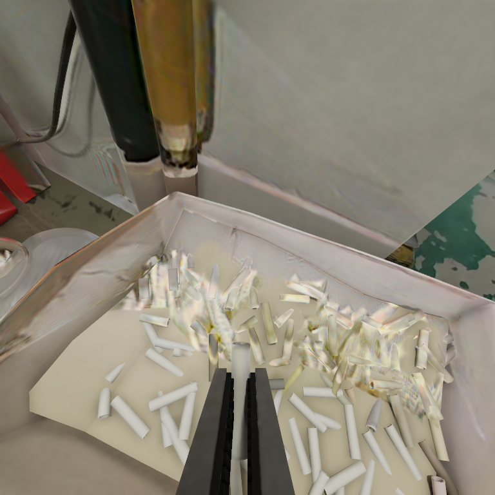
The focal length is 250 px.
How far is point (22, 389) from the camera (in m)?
0.149
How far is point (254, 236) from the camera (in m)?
0.220
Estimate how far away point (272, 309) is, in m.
0.210
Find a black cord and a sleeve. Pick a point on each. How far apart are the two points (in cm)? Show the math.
Black cord: pixel (62, 65), depth ≈ 21.8 cm
Sleeve: pixel (271, 336), depth ≈ 19.5 cm
Difference across the image ≈ 29.0 cm
Depth difference = 21.8 - 19.5 = 2.3 cm
Total distance = √(difference across the image² + depth difference²) = √(29.0² + 2.3²) = 29.1 cm
